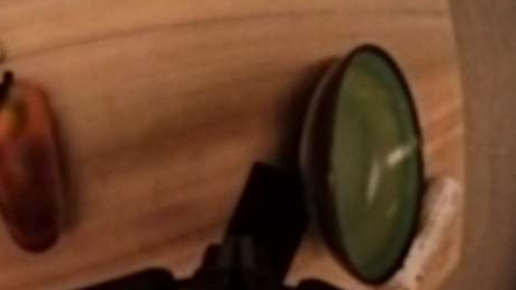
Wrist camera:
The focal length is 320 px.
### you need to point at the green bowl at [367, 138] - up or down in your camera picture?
up

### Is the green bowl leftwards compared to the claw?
no

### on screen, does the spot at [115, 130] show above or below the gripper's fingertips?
above

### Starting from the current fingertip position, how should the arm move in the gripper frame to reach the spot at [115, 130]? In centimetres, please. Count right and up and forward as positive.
[-8.2, +5.6, +6.6]

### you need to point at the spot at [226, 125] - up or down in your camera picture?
up

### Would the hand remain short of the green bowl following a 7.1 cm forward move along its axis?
yes

